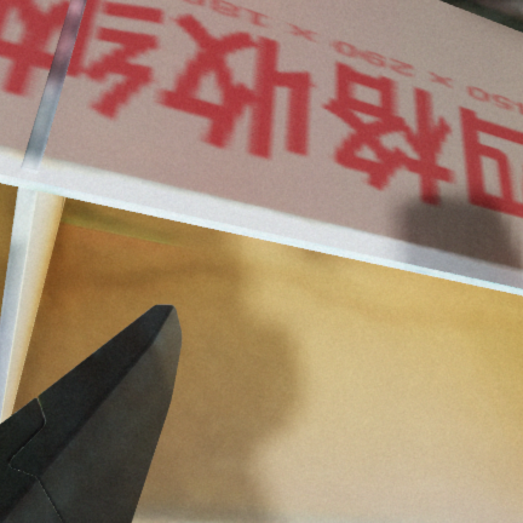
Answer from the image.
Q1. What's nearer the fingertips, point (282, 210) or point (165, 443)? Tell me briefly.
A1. point (282, 210)

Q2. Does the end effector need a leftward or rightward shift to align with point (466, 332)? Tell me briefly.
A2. From what I can see, right.

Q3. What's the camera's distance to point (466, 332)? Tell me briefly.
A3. Approximately 0.390 metres.

